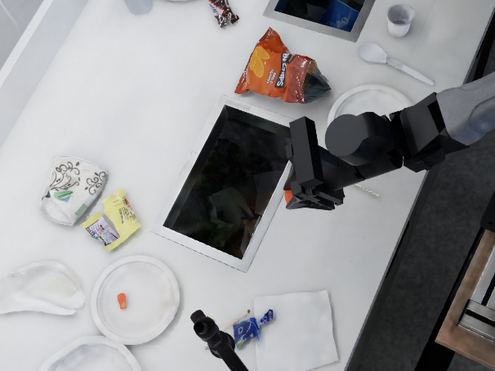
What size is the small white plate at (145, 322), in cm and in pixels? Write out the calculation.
Physical size ~ 15.2 cm
Opposite edges: (101, 332), (167, 266)
Apparent size = sqrt((167 - 101)**2 + (332 - 266)**2) = 93 px
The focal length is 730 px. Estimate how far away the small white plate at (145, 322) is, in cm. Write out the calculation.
Depth = focal length * physical size / apparent size = 730 * 15.2 / 93 = 119.3 cm
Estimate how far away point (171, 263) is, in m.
1.239
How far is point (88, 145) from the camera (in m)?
1.356
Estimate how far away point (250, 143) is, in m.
1.661
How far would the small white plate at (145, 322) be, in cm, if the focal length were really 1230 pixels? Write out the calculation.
Depth = focal length * physical size / apparent size = 1230 * 15.2 / 93 = 201.0 cm
